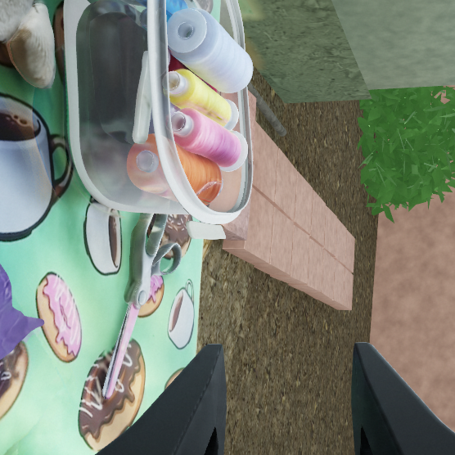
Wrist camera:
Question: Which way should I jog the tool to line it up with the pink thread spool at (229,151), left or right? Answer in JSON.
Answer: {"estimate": "left"}

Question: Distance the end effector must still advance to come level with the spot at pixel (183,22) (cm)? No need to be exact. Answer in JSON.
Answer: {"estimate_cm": 25}

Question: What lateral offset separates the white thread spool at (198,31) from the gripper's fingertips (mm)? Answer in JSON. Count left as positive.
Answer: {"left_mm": 46}

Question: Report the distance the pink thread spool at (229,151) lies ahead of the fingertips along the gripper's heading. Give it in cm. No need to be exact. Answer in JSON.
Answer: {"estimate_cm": 24}

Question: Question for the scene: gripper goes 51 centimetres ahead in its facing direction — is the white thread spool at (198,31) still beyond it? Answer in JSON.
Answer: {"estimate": false}

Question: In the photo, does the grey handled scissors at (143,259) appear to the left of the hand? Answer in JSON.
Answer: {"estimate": true}

